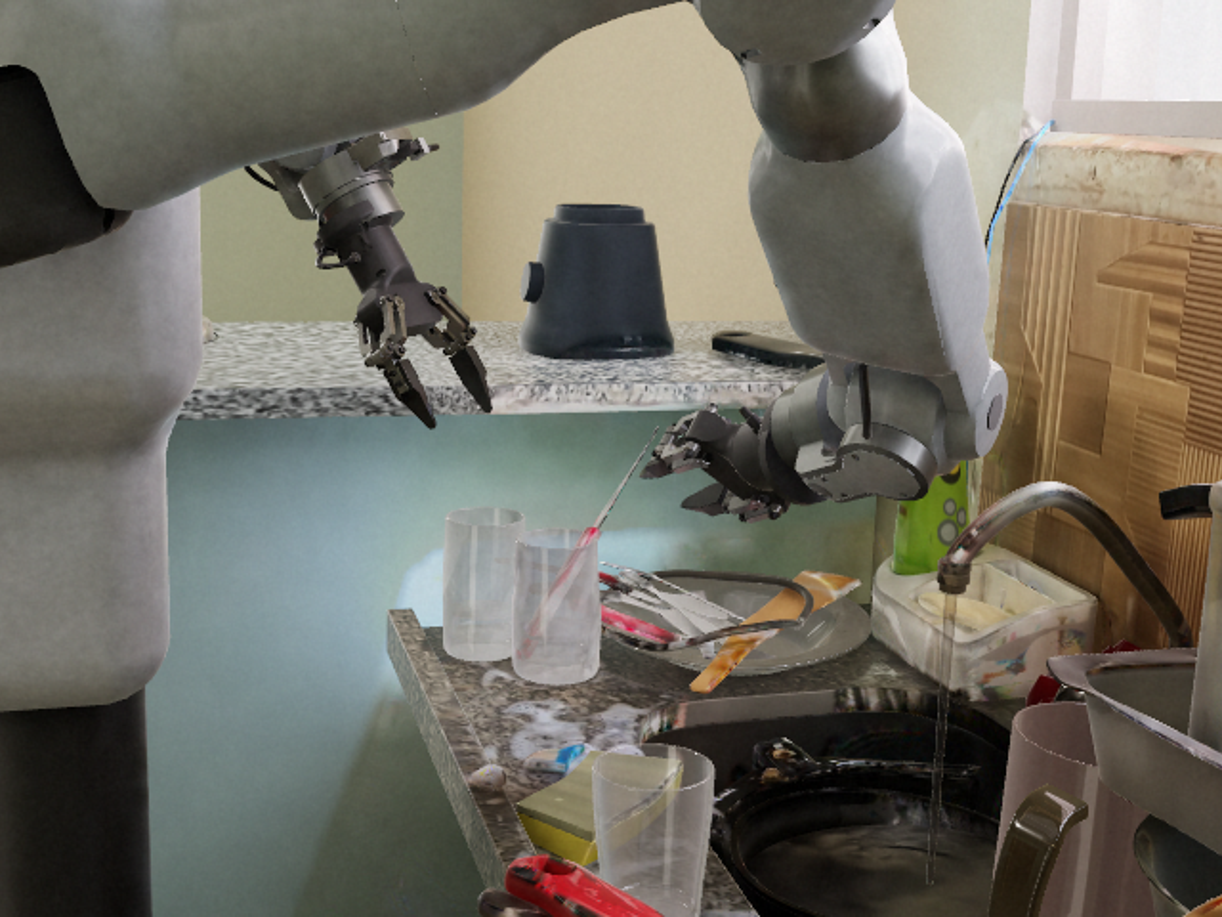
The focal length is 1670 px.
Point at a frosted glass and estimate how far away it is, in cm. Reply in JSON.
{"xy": [550, 637], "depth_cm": 131.1}
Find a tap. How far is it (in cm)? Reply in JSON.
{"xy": [1125, 558], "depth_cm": 111.1}
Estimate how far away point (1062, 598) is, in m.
1.38
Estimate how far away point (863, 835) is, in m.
1.24
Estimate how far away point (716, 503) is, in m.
1.21
